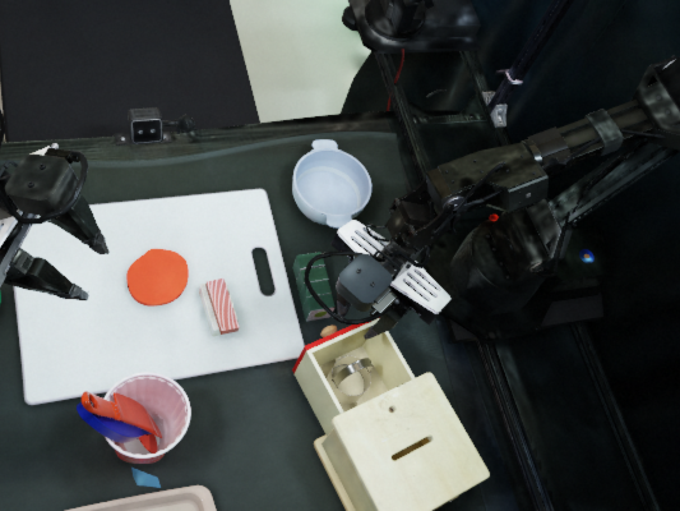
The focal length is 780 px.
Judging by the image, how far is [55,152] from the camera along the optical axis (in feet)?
2.28

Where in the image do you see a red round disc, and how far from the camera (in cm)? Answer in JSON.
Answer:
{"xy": [162, 280], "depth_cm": 107.1}

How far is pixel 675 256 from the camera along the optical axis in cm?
108.0

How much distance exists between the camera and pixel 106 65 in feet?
4.61

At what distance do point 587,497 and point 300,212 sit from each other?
586mm

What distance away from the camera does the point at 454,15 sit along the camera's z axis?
1403 mm

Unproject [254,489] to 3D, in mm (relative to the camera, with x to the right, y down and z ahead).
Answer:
(-108, 295, 985)

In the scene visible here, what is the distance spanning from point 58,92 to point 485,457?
93.2 centimetres

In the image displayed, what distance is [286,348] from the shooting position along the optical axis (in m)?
1.08

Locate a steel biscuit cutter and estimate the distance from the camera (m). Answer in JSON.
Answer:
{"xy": [365, 372], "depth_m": 1.060}

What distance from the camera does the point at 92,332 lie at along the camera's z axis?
40.31 inches

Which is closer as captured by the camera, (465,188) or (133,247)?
(465,188)

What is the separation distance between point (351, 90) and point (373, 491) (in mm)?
1308

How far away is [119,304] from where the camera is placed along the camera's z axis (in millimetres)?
1050

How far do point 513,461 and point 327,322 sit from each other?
12.86 inches

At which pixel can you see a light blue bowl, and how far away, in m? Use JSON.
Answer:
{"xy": [324, 174], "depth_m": 1.234}

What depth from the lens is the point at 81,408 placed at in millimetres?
822

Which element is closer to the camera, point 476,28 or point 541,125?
point 541,125

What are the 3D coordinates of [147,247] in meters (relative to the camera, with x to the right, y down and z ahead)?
(-0.270, -0.012, 1.100)

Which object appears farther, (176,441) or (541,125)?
(541,125)
